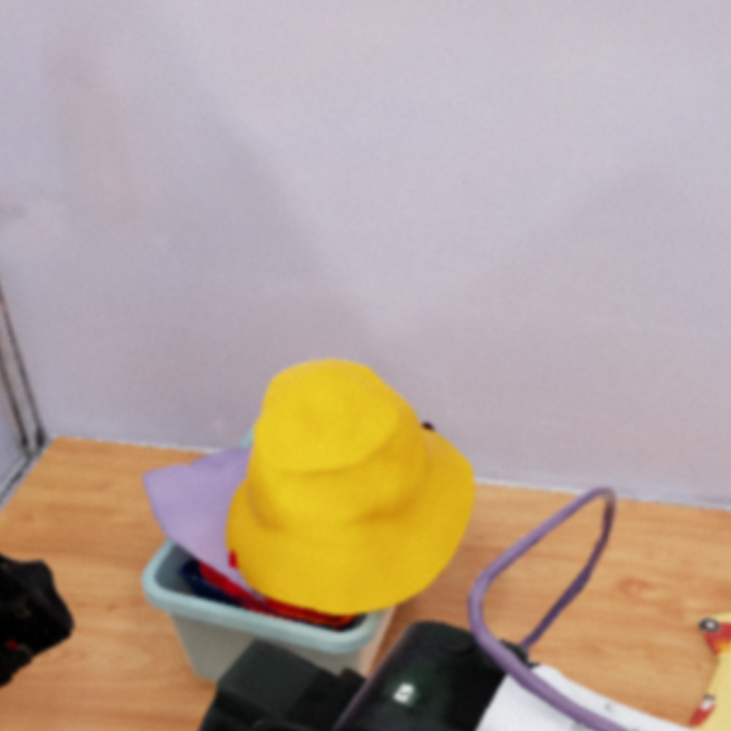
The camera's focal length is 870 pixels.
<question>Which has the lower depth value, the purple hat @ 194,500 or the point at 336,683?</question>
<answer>The point at 336,683.</answer>
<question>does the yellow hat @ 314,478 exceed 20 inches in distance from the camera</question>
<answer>Yep.</answer>
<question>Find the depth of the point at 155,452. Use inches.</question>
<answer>45.2 inches.</answer>
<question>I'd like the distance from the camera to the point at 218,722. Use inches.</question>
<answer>16.4 inches.</answer>
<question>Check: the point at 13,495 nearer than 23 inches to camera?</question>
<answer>Nope.</answer>
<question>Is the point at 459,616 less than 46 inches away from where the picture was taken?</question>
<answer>Yep.</answer>
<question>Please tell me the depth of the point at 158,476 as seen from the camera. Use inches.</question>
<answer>32.8 inches.</answer>
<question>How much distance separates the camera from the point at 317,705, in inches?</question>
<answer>15.8 inches.</answer>
